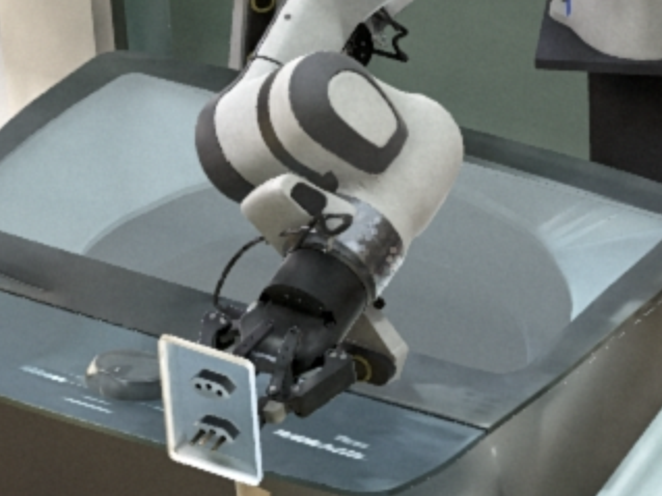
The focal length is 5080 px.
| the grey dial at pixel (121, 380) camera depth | 4.3 m. |
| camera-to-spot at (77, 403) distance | 4.3 m. |
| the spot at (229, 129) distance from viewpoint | 4.2 m. |
